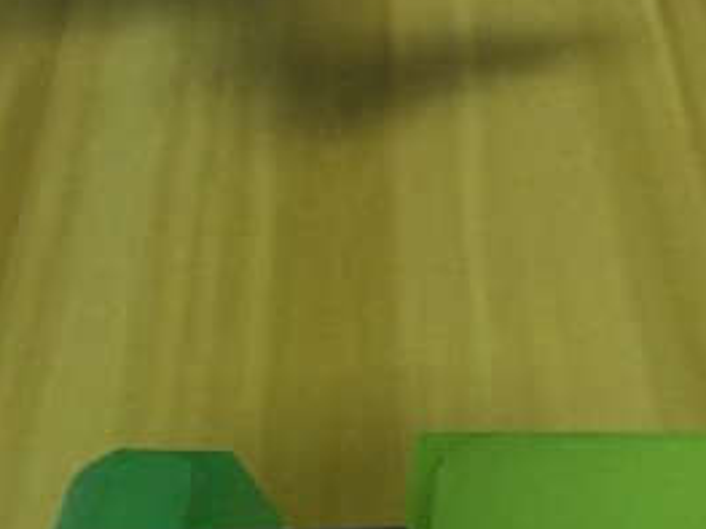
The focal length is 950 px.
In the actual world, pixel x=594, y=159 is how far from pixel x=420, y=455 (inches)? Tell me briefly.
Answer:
My estimate is 7.3 inches.
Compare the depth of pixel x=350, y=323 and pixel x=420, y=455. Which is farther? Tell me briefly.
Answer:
Pixel x=350, y=323 is further away.
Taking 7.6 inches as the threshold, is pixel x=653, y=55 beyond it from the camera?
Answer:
Yep.
